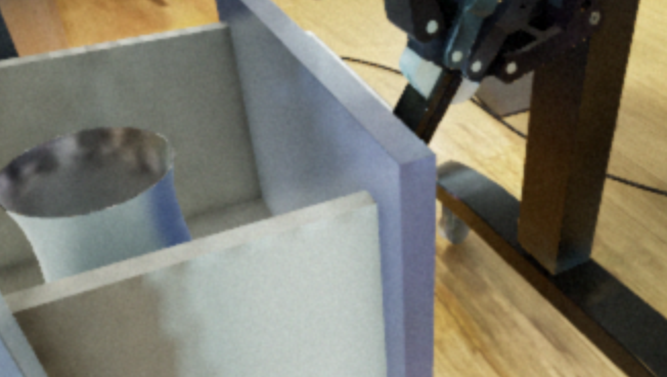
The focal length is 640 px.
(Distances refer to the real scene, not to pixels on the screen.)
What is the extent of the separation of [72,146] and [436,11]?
204 mm

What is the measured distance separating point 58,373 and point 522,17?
0.243 meters

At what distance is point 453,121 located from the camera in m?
1.453

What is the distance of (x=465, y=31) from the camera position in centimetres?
26.8

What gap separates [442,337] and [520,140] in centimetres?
60.4

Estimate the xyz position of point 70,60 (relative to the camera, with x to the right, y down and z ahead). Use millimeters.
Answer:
(-173, -84, 465)

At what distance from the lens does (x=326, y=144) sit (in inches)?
13.44

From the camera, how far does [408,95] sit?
297mm

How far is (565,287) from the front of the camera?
746 millimetres

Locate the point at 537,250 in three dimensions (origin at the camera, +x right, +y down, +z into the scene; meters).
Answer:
(0.256, 0.077, 0.775)

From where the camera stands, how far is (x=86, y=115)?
48.6 cm

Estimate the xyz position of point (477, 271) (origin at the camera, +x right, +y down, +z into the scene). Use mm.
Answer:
(239, 136, 1028)

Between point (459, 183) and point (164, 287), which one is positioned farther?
point (459, 183)

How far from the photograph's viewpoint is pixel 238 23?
0.460 metres

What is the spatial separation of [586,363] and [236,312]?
0.707 metres

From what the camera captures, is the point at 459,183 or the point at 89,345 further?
the point at 459,183

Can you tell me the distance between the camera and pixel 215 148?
0.535m

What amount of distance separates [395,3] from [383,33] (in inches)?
67.07

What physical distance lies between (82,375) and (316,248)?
111 millimetres

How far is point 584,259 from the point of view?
76.1cm
